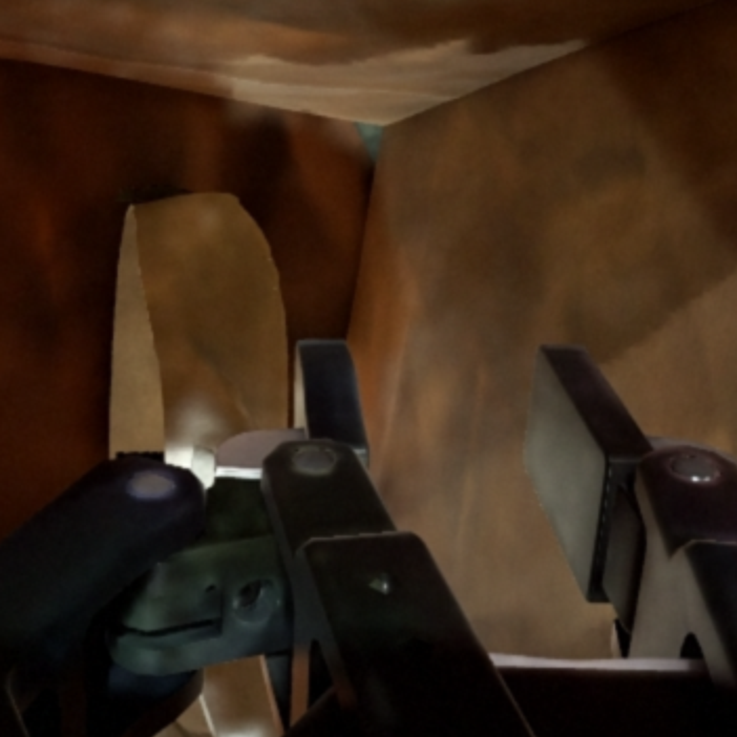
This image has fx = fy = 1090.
For the jaws to reach the spot at 171,74, they need to travel 6 cm to the left, 2 cm up and 24 cm forward.
The spot at 496,120 is located 19 cm from the end effector's fingertips.
